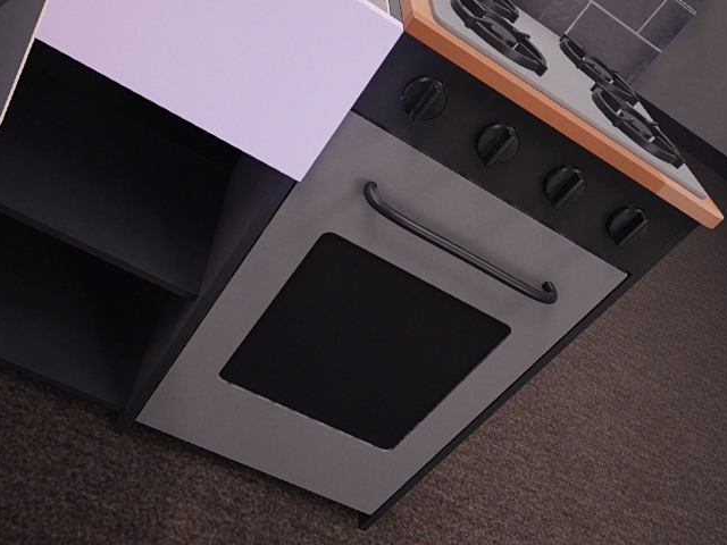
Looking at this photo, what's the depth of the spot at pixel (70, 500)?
70.9 cm
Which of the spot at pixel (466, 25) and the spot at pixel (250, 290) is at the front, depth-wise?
the spot at pixel (466, 25)
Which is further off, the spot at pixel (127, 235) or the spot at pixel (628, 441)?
the spot at pixel (628, 441)
